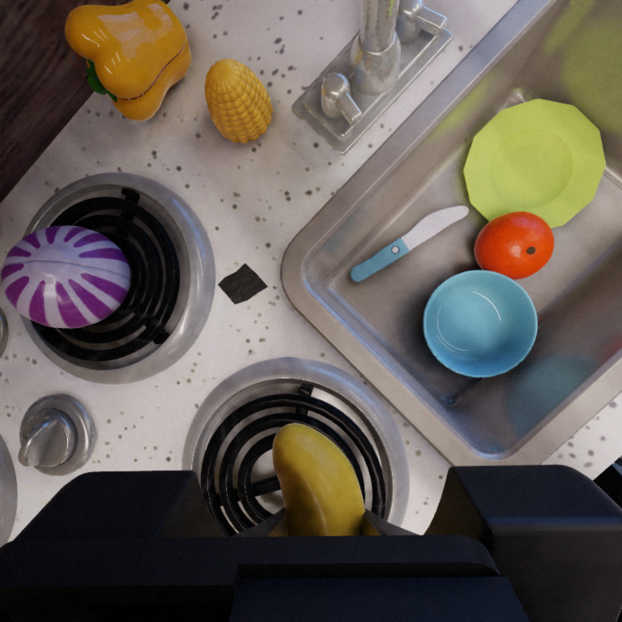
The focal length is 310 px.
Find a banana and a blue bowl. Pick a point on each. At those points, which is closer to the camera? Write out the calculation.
Banana: at (309, 466), depth ≈ 12.0 cm
Blue bowl: at (477, 320), depth ≈ 25.0 cm
Comparison: 12.0 < 25.0
Closer: banana
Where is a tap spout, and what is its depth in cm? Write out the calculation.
Location: (382, 17)
Opposite edges: (361, 25), (395, 26)
Size in the image = √((395 - 361)² + (26 - 25)²) = 34 px
Actual size ≈ 1.6 cm
Depth = focal length · actual size / size in the image = 310 · 1.6 / 34 = 14.6 cm
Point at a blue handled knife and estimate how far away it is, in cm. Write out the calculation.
Location: (423, 234)
Opposite edges: (350, 276), (462, 205)
Size in the image = √((462 - 350)² + (276 - 205)²) = 133 px
Actual size ≈ 10.6 cm
Depth = focal length · actual size / size in the image = 310 · 10.6 / 133 = 24.7 cm
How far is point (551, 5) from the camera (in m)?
0.18
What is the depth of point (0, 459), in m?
0.21
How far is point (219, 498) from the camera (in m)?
0.18
